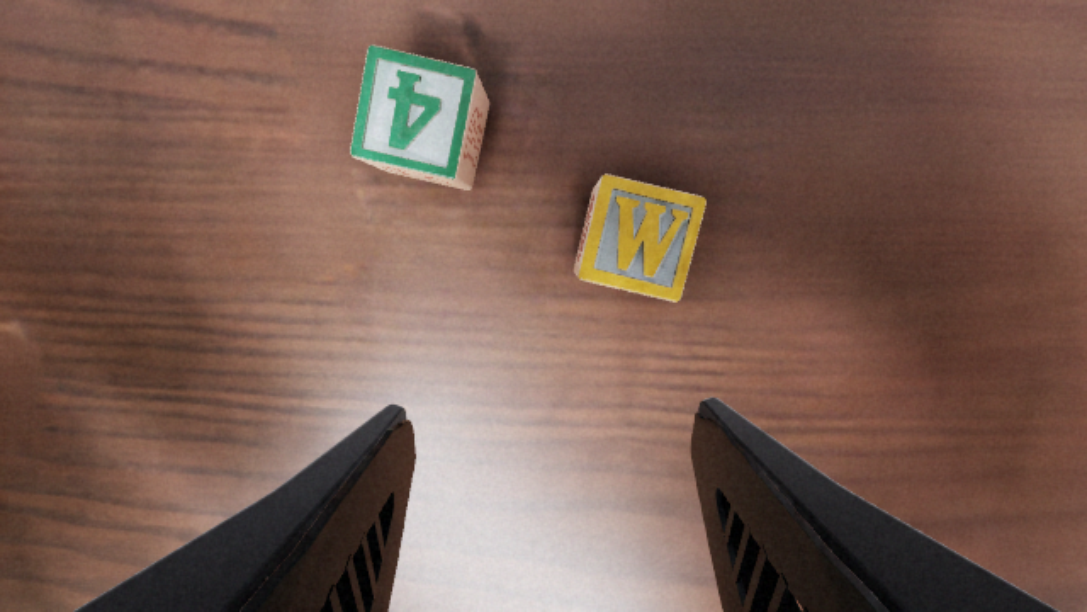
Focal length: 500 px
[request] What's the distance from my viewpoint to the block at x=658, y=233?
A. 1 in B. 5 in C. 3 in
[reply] B
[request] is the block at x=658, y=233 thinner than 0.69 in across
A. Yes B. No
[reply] B
